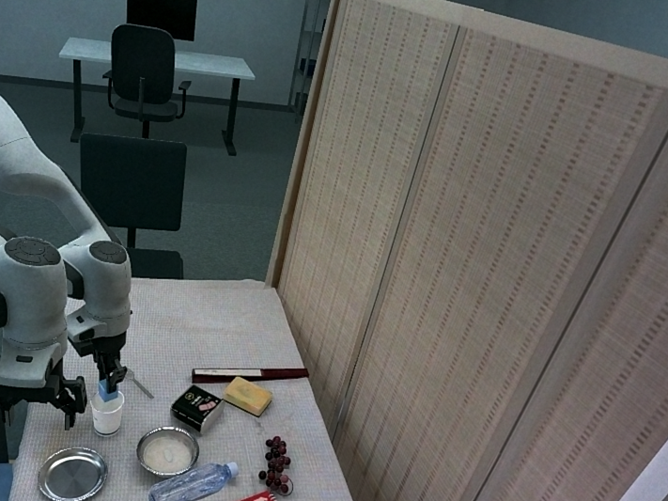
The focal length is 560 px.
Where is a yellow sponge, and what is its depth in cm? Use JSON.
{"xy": [256, 404], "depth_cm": 140.5}
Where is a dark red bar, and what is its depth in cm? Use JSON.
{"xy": [209, 372], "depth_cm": 148.6}
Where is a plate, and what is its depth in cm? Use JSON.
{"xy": [76, 465], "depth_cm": 120.9}
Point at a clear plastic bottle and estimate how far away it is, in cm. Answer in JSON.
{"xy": [194, 487], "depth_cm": 114.9}
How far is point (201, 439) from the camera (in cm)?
132.5
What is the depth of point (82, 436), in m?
1.280
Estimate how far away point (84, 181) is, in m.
2.398
